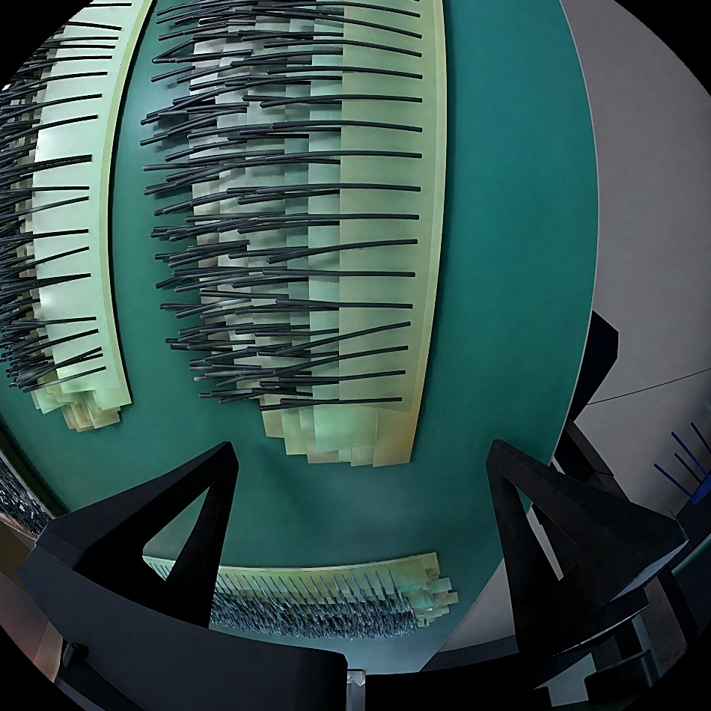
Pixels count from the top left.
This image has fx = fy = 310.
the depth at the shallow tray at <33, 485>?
Roughly 157mm

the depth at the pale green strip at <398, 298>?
Roughly 90mm

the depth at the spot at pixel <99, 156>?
Roughly 66mm

